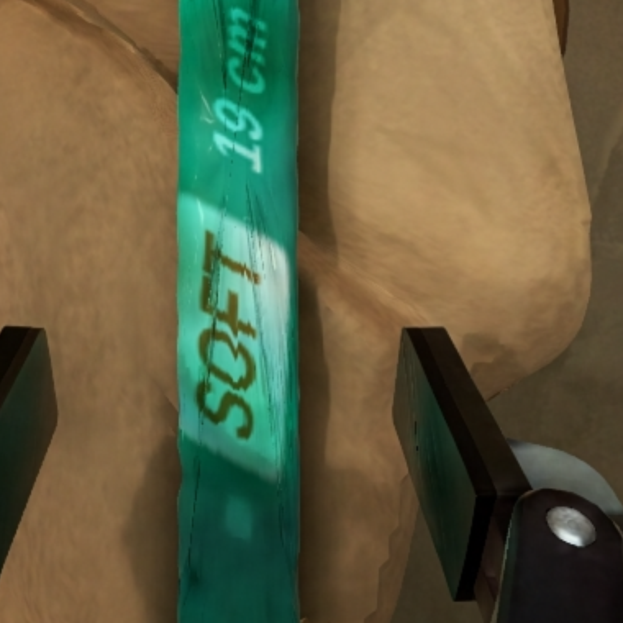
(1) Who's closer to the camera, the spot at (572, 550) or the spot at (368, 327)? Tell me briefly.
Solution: the spot at (572, 550)
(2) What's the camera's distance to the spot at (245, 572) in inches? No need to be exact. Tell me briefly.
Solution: Estimated at 6 inches.
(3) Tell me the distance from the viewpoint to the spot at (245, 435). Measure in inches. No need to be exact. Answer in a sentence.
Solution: Its depth is about 6 inches.
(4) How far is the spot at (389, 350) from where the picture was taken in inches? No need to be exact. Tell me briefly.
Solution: 7 inches.
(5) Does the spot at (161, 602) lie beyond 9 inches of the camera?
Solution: no
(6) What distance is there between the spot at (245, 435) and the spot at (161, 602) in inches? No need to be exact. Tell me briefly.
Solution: roughly 2 inches
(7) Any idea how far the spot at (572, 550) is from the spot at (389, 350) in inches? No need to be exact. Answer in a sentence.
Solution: I get 4 inches.
